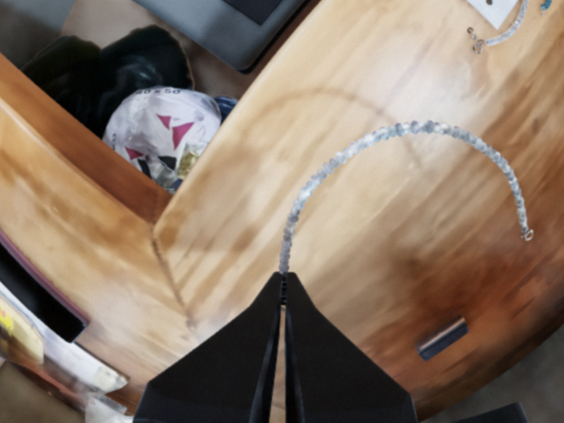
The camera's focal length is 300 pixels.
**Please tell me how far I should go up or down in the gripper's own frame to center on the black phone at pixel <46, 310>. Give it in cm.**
down by 12.7 centimeters

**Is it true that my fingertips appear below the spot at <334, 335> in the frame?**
no

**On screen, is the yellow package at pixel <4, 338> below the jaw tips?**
yes

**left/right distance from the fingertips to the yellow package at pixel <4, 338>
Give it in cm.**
left by 36.1 centimeters

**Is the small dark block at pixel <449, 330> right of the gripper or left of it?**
right

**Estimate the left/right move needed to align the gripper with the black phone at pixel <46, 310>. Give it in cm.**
left by 24.9 centimeters

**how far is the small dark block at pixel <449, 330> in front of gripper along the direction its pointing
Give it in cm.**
~5.5 centimeters

